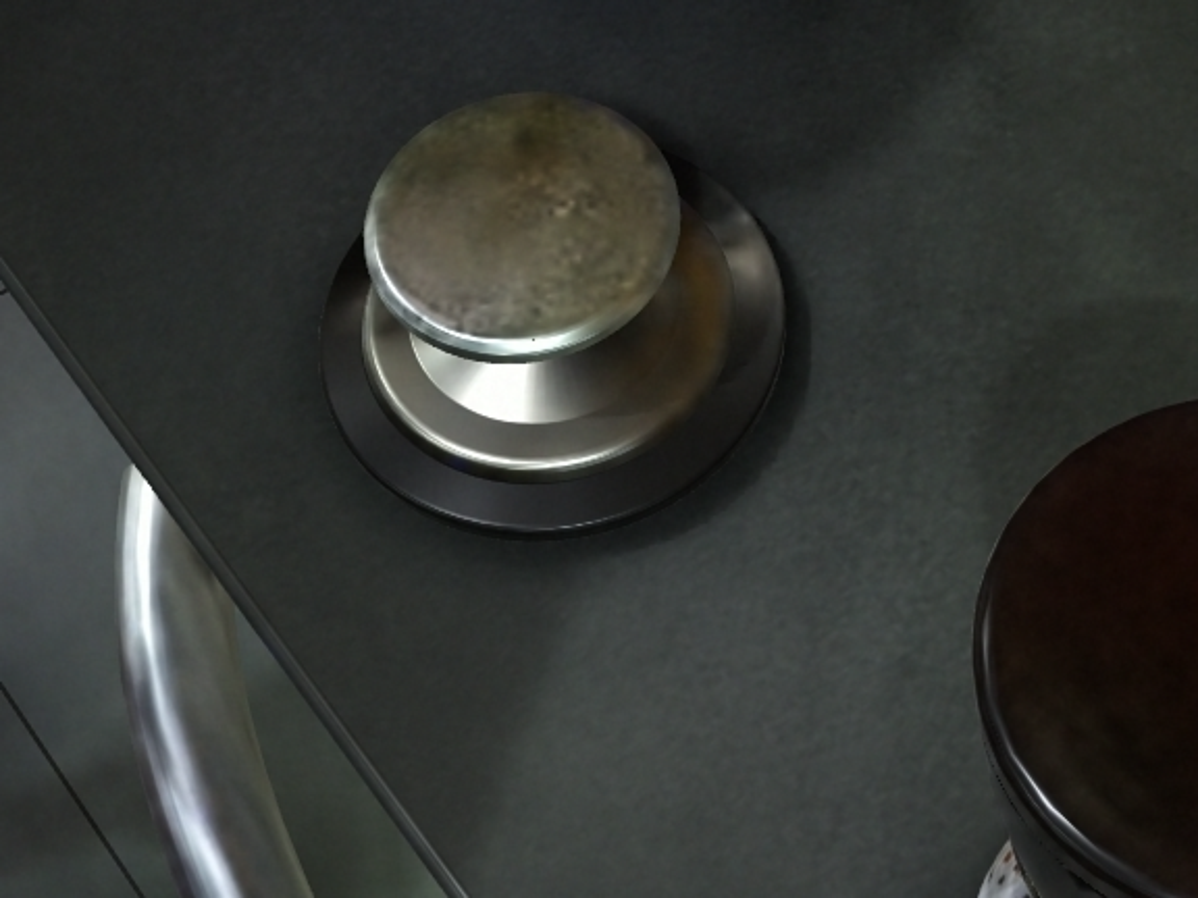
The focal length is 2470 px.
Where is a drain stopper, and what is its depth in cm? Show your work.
Position in the image: (587, 404)
Opposite edges: (360, 233), (752, 430)
Apparent size = sqrt((752 - 360)**2 + (430 - 233)**2) = 439 px
Physical size ~ 7.3 cm
Distance = focal length * physical size / apparent size = 2470 * 7.3 / 439 = 41.1 cm
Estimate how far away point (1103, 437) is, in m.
0.27
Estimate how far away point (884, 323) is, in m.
0.44
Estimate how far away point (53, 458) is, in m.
1.41
